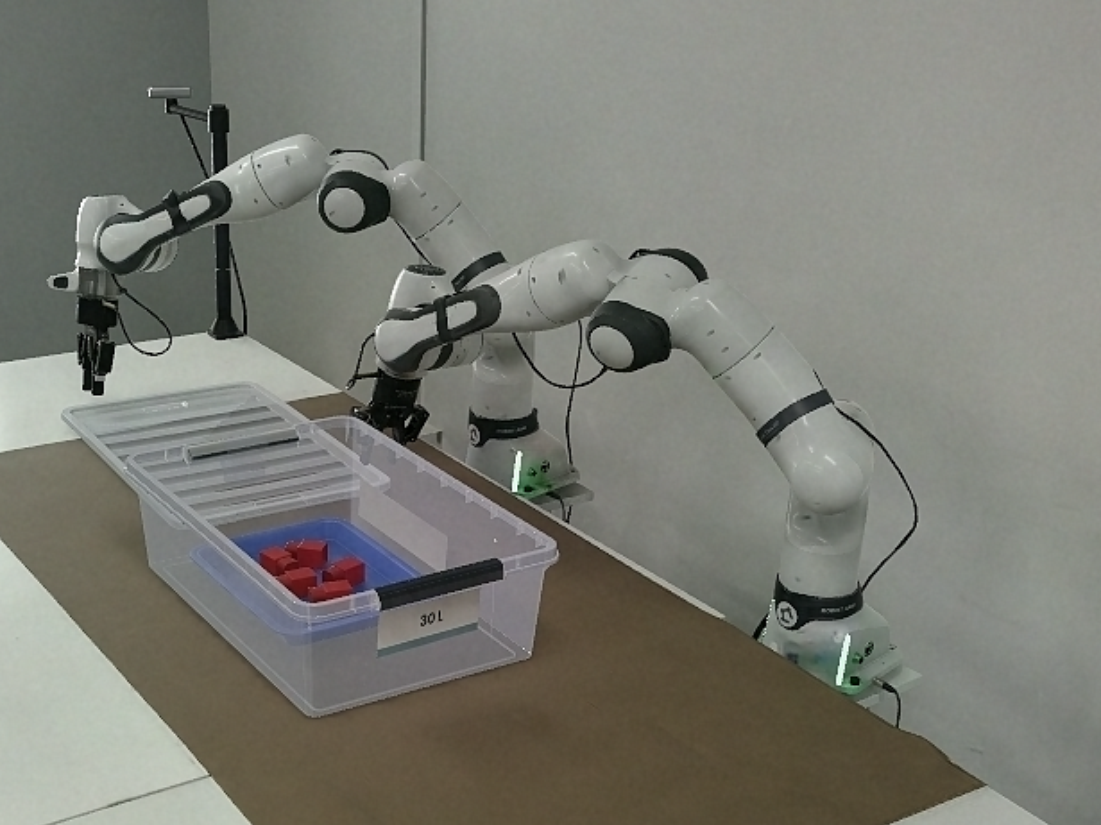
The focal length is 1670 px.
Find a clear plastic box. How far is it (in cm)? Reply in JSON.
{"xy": [341, 650], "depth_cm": 205.1}
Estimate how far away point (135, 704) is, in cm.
212.0
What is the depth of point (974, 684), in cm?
278.9
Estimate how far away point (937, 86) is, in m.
2.598
